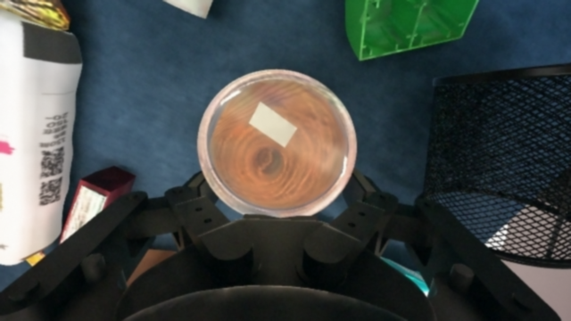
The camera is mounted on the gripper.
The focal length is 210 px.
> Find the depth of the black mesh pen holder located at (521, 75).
9.4 cm
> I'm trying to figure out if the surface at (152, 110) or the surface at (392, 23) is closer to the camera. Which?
the surface at (392, 23)
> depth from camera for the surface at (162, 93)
16.7 cm
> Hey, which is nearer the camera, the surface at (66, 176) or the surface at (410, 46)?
the surface at (410, 46)
